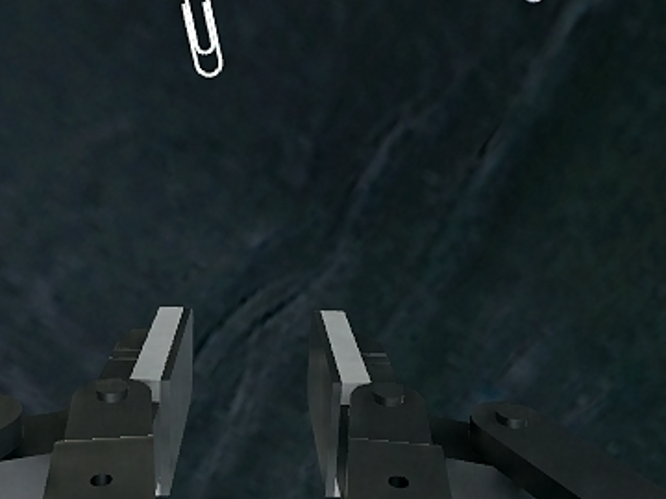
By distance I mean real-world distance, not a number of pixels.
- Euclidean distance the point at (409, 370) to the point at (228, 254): 68 millimetres
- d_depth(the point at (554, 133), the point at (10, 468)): 108 millimetres
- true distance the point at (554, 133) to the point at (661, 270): 56 millimetres
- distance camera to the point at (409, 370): 227 millimetres
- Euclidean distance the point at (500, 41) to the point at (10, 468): 163 millimetres
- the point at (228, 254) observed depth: 213 millimetres
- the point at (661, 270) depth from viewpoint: 224 millimetres
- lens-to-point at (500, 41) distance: 202 millimetres
